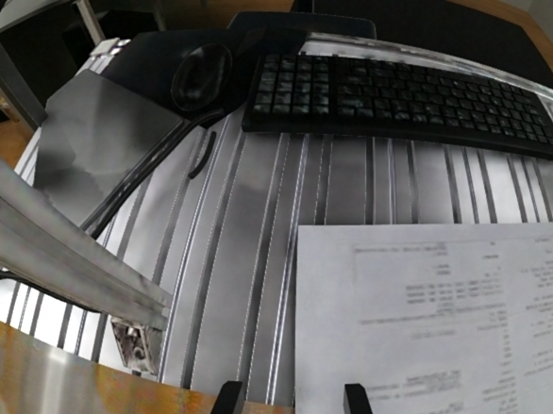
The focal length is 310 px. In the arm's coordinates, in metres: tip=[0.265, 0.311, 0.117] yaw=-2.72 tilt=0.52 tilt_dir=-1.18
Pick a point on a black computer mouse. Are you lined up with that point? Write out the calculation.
Black computer mouse: at (197, 80)
Going straight down, the gripper lands at: (293, 389)
Gap right in the picture ≈ -0.098 m
Gap up in the picture ≈ 0.265 m
Picture right, in the arm's axes = (cos(yaw), sin(yaw)) = (cos(-2.72), sin(-2.72)) = (-0.912, -0.409)
Picture up, in the arm's axes = (-sin(yaw), cos(yaw)) = (0.409, -0.912)
Move = gap right × picture right + gap up × picture up = -0.098 × (-0.912, -0.409) + 0.265 × (0.409, -0.912) = (0.198, -0.202) m
Target = tip + move = (0.265, 0.311) + (0.198, -0.202) = (0.463, 0.109) m
Length of the move = √(0.198² + (-0.202)²) = 0.283 m
Lined up (within 0.02 m)? 0.283 ≥ 0.02, so no
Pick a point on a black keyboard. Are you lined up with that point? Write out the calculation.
Black keyboard: at (391, 100)
Going straight down, the gripper lands at: (293, 389)
Gap right in the picture ≈ 0.094 m
Gap up in the picture ≈ 0.253 m
Picture right, in the arm's axes = (cos(yaw), sin(yaw)) = (cos(-2.72), sin(-2.72)) = (-0.912, -0.409)
Picture up, in the arm's axes = (-sin(yaw), cos(yaw)) = (0.409, -0.912)
Move = gap right × picture right + gap up × picture up = 0.094 × (-0.912, -0.409) + 0.253 × (0.409, -0.912) = (0.018, -0.269) m
Target = tip + move = (0.265, 0.311) + (0.018, -0.269) = (0.283, 0.042) m
Length of the move = √(0.018² + (-0.269)²) = 0.270 m
Lined up (within 0.02 m)? 0.270 ≥ 0.02, so no
